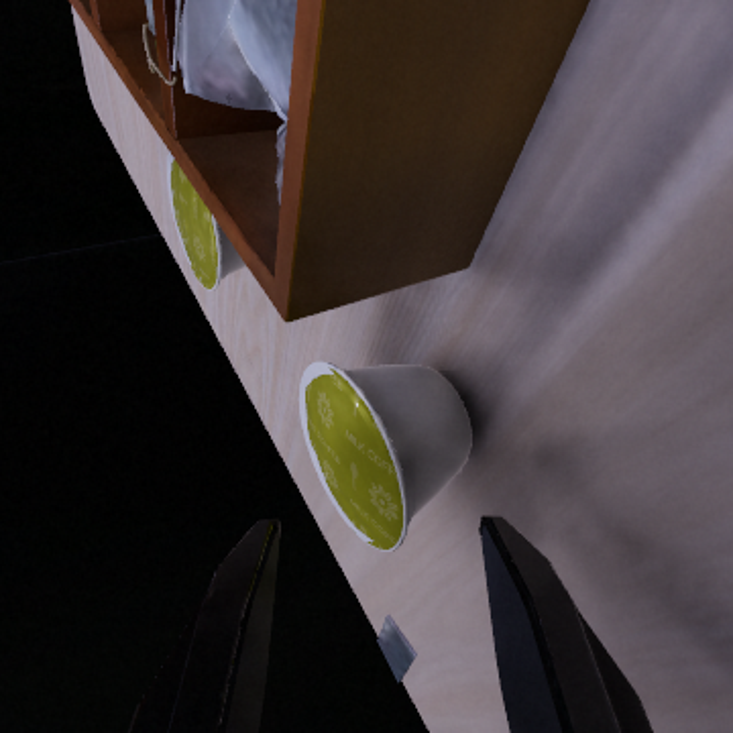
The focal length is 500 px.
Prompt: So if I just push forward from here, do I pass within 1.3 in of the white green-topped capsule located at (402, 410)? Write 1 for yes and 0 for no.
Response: 1

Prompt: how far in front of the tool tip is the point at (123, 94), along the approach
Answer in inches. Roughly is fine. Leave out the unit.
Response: 13

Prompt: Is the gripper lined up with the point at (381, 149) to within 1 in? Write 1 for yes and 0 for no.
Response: 0

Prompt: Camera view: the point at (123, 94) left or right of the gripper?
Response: left

